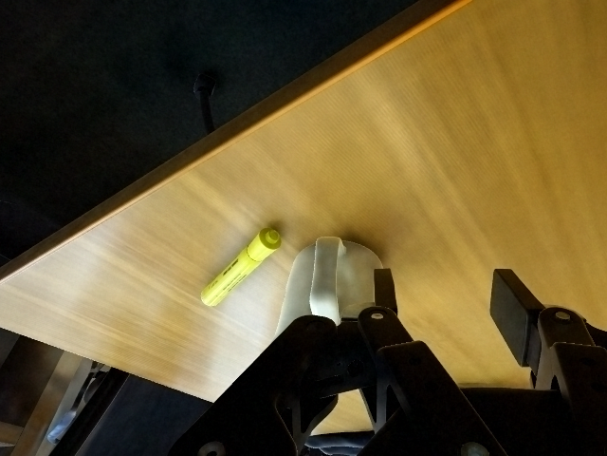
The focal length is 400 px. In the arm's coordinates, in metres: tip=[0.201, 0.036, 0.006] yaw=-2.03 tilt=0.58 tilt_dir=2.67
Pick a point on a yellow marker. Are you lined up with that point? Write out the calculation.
Yellow marker: at (214, 294)
Going straight down, the gripper lands at: (419, 135)
Error right in the image ≈ -0.164 m
Error up in the image ≈ -0.157 m
Image right, in the arm's axes = (cos(yaw), sin(yaw)) = (cos(-2.03), sin(-2.03)) = (-0.443, -0.896)
Image up, in the arm's axes = (-sin(yaw), cos(yaw)) = (0.896, -0.443)
Move = error right * image right + error up * image up = -0.164 * (-0.443, -0.896) + (-0.157) * (0.896, -0.443) = (-0.068, 0.216) m
New position = tip + move = (0.201, 0.036) + (-0.068, 0.216) = (0.133, 0.252) m
Length of the move = sqrt((-0.068)^2 + 0.216^2) = 0.226 m
Lined up (within 0.02 m)? 0.226 >= 0.02, so no
